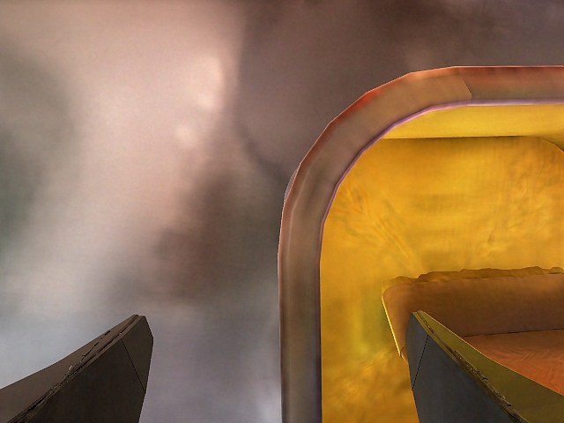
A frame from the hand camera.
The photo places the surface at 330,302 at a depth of 8 inches.
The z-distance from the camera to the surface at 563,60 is 9 inches.
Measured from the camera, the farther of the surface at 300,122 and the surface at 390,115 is the surface at 300,122.
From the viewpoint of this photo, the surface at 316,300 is 5 inches away.
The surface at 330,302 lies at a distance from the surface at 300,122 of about 3 inches.
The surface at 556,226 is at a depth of 8 inches.
